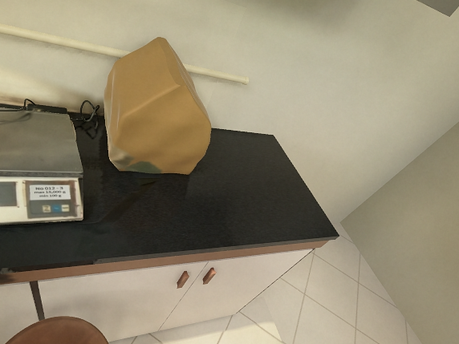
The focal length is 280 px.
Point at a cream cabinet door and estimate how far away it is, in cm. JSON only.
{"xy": [120, 315], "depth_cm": 104.7}
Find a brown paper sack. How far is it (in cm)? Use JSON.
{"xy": [140, 111], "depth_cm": 67.4}
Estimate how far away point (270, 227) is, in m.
0.92
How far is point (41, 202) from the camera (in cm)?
65.1
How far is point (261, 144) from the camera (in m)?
1.25
